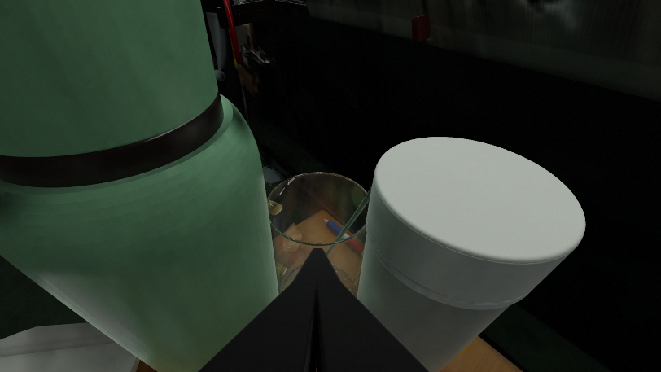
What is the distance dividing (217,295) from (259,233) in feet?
0.087

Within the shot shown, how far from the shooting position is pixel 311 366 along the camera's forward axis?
0.084 m

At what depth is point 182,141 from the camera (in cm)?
6.7

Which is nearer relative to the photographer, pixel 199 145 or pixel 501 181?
pixel 199 145

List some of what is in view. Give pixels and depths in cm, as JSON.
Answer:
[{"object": "mint green thermos", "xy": [170, 153], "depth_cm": 6.6}]

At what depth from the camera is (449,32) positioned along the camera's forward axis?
1.041 ft

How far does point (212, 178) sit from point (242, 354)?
0.045 meters

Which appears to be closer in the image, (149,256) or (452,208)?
(149,256)

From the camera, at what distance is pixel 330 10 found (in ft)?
1.416

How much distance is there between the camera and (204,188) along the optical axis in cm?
7.0

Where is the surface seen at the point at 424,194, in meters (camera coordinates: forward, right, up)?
(0.095, 0.033, -0.003)

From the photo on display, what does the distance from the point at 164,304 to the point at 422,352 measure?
4.51 inches

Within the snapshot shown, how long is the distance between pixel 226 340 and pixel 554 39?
13.61 inches

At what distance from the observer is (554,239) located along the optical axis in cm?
8.1

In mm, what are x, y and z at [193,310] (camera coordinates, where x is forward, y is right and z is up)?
(87, -48, -44)

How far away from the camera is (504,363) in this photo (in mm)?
210

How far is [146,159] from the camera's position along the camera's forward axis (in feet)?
0.203

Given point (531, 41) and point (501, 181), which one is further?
point (531, 41)
